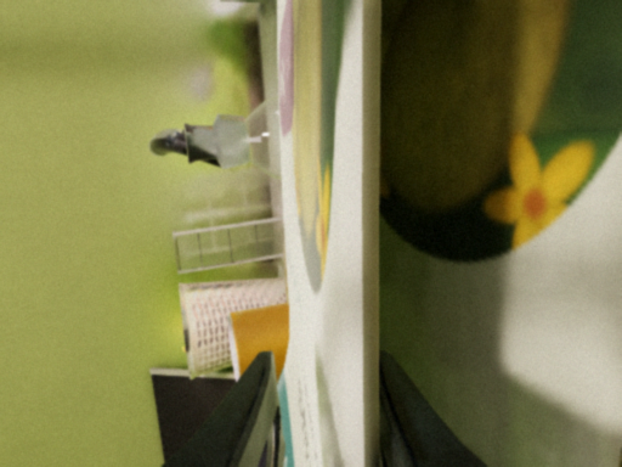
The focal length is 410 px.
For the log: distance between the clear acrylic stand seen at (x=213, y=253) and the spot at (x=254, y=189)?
14.5 centimetres
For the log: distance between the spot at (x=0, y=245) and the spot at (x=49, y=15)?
30.6 centimetres
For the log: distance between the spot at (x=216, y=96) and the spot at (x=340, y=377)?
60.6 centimetres
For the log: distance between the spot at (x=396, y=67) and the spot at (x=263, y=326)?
33.7 centimetres
